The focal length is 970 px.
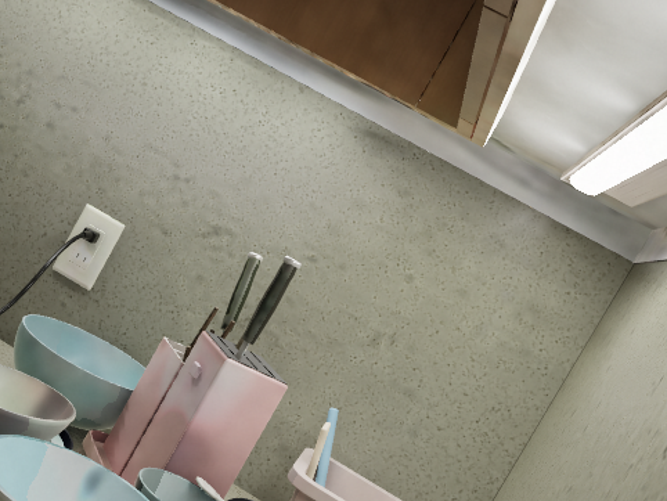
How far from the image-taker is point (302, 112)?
1472 mm

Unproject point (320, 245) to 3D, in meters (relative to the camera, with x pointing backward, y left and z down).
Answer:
(-1.462, 0.020, -0.007)

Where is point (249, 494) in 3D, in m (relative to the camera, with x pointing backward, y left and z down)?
(-1.453, 0.127, 0.371)

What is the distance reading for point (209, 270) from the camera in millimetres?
1476

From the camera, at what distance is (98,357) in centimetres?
144.3

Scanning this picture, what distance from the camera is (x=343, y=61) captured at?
1164 mm

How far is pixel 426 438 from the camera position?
1.44m

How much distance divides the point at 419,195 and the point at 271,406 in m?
0.47

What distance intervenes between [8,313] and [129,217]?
0.25 metres

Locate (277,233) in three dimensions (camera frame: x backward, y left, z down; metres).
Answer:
(-1.469, 0.085, -0.026)

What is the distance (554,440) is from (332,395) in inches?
13.47

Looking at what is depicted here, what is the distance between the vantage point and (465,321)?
1438 mm

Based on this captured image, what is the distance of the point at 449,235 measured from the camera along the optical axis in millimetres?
1445

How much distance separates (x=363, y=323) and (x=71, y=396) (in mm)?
447

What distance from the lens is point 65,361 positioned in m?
1.23

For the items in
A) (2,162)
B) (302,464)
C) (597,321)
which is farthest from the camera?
(2,162)

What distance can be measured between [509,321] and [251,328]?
0.48 meters

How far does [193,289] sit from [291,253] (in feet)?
0.53

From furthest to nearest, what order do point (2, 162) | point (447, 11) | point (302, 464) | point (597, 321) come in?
point (2, 162)
point (597, 321)
point (302, 464)
point (447, 11)

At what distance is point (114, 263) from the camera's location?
149.0cm

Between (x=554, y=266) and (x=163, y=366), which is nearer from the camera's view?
(x=163, y=366)

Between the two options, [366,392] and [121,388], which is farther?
[366,392]

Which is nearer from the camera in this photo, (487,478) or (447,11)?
(447,11)
